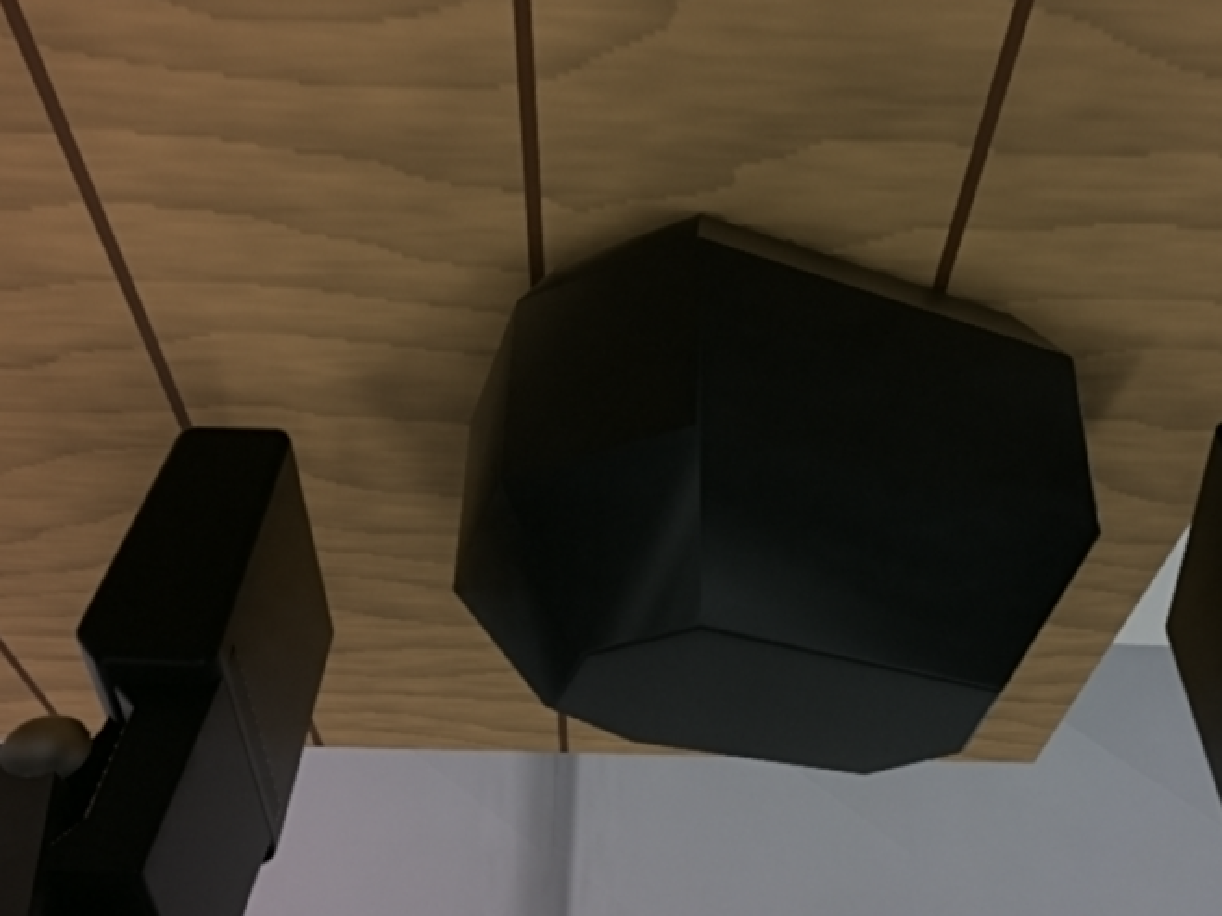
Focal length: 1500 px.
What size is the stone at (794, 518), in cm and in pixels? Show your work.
Real span: about 3.8 cm
Edges: (473, 414), (1056, 604)
Span in the image = sqrt((1056 - 473)^2 + (604 - 414)^2) = 613 px
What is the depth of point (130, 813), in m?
0.073
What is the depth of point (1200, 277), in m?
0.098
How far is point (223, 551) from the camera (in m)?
0.085
